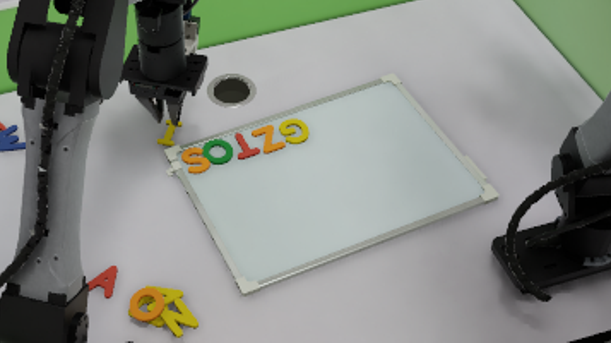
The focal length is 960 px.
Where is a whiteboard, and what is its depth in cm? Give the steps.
Position in the image: (319, 198)
Edge pixels: (203, 223), (442, 132)
Apparent span = sqrt((442 - 203)^2 + (223 - 132)^2) = 256 px
Physical span: about 34.4 cm
Depth = focal length * physical span / apparent span = 960 * 34.4 / 256 = 129.0 cm
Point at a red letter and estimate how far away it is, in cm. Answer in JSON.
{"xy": [105, 276], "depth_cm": 111.9}
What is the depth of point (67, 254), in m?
0.903
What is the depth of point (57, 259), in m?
0.893
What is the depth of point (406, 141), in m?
1.249
